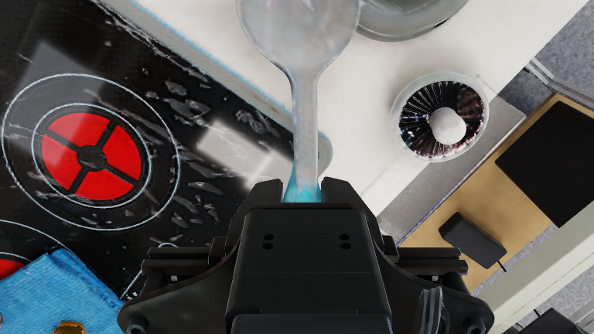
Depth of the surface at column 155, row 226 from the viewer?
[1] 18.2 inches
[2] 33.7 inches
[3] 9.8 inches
3
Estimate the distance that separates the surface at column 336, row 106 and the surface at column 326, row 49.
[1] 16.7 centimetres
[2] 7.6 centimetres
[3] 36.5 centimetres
2
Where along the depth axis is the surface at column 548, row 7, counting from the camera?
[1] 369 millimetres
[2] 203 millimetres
2
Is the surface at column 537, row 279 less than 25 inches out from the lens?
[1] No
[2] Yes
2
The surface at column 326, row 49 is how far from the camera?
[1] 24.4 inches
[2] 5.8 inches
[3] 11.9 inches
2
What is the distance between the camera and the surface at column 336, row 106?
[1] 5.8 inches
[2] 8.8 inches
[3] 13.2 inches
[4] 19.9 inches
2
